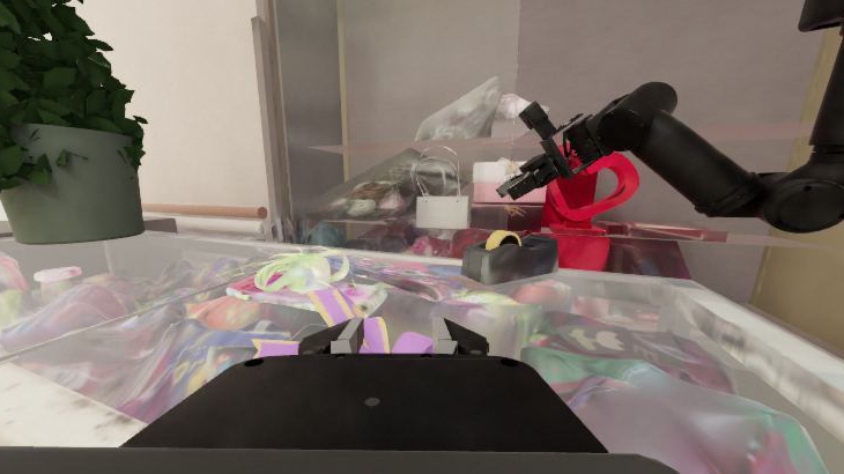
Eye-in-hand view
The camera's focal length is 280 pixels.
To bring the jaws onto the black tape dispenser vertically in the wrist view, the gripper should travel 26 mm up.
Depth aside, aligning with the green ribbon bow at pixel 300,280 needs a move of 107 mm left and 17 mm up.
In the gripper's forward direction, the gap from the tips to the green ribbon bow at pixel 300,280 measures 124 mm.
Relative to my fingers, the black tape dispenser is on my right.
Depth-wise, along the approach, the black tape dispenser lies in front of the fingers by 218 mm.
